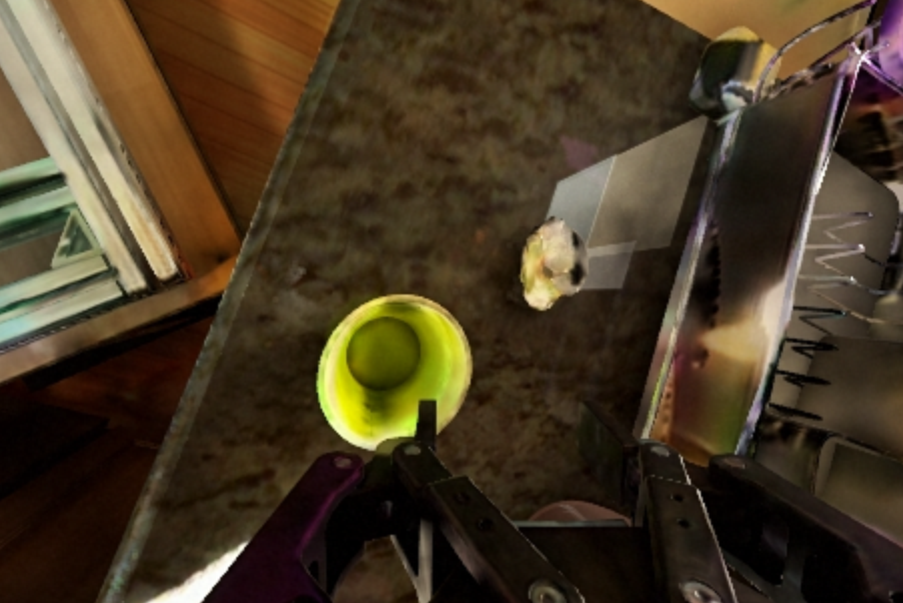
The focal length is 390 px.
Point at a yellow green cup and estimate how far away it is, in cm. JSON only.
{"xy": [397, 353], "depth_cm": 28.7}
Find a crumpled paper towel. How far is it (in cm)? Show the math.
Location: (551, 255)
Endpoints: (520, 279), (584, 242)
Span in pixels = sqrt((584 - 520)**2 + (279 - 242)**2) = 74 px
Actual span ~ 5.5 cm
Depth = focal length * actual span / span in pixels = 390 * 5.5 / 74 = 29.0 cm
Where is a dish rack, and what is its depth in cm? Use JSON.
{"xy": [749, 273], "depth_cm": 27.4}
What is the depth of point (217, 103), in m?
1.060
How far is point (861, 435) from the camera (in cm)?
30.0
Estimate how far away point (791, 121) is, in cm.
28.4
